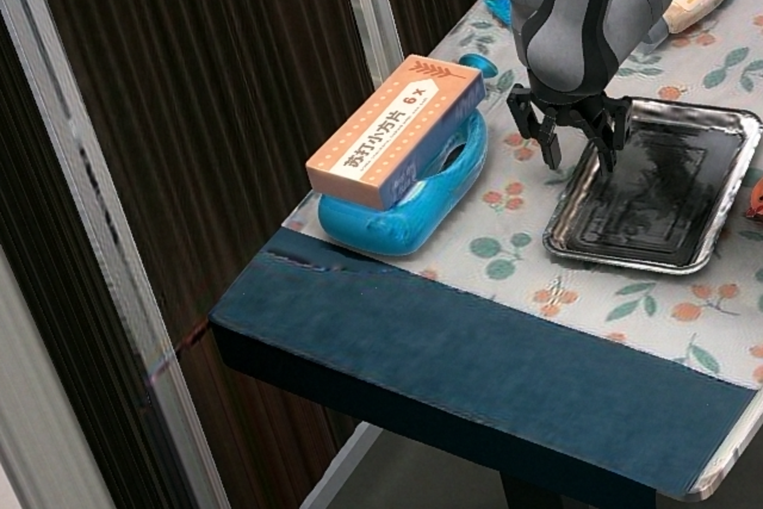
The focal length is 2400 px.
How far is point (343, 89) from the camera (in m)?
3.034
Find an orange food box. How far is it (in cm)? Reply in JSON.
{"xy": [426, 103], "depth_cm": 262.3}
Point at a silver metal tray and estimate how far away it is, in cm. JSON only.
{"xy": [638, 221], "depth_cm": 256.8}
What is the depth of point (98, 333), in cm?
252.0
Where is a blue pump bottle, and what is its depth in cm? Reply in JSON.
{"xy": [434, 206], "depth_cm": 258.3}
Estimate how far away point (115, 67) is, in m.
2.618
